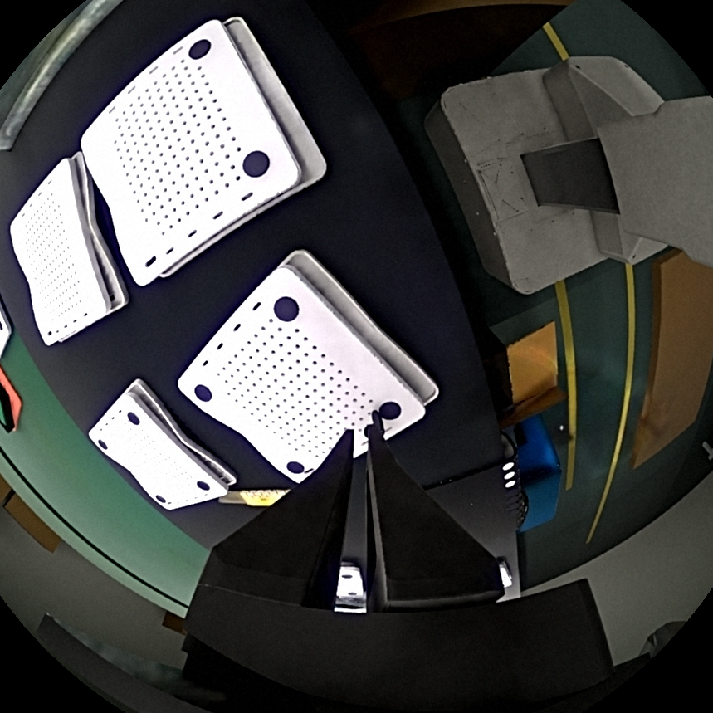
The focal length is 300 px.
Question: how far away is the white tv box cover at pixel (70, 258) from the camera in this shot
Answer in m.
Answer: The camera is 0.114 m from the white tv box cover at pixel (70, 258).

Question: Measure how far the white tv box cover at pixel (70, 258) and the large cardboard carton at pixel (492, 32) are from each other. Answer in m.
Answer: Around 0.728 m.

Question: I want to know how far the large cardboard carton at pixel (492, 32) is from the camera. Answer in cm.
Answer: 28.1 cm, roughly.

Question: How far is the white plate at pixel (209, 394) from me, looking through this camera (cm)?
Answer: Its depth is about 15.2 cm.

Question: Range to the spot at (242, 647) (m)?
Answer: Approximately 0.028 m.

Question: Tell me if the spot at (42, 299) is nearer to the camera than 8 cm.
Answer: no

